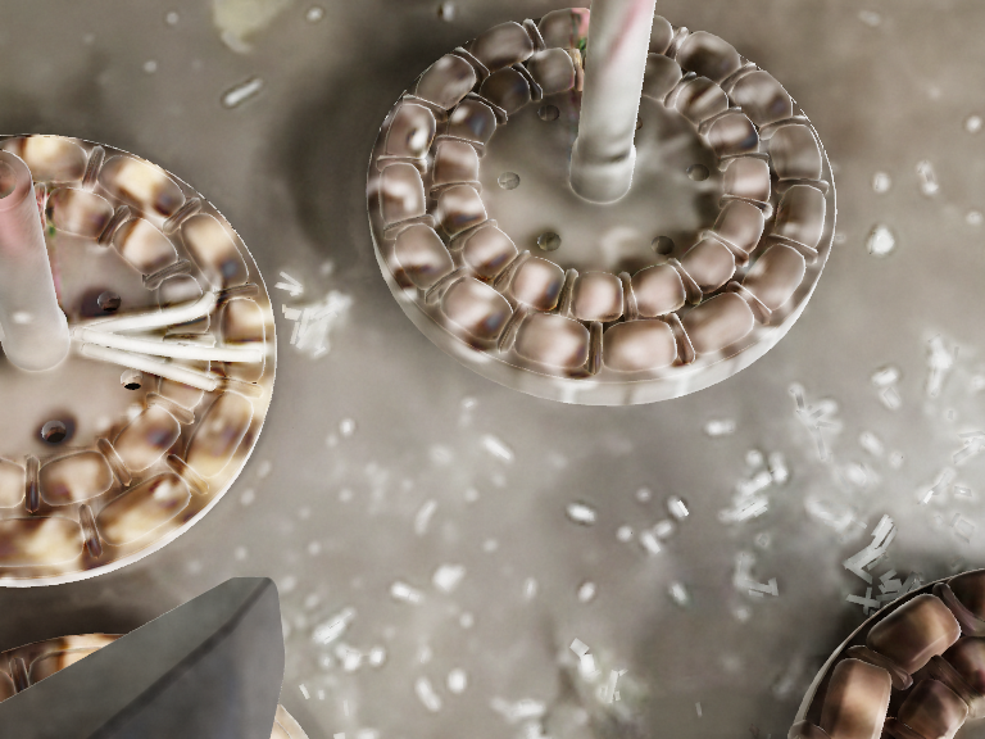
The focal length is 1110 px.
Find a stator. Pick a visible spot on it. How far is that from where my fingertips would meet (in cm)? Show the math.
Where the fingertips would meet: at (652, 623), depth ≈ 10.7 cm
Stator: at (535, 240), depth ≈ 31.8 cm
Forward = object depth - fingertip depth = 31.8 - 10.7 = 21.1 cm
Right of the fingertips ≈ -0.3 cm
Down from the fingertips ≈ -6.1 cm
Distance = √(forward² + right² + down²) = √(21.1² + (-0.3)² + (-6.1)²) = 22.0 cm
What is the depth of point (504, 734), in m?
0.331
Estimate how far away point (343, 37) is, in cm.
39.0
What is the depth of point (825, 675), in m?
0.294
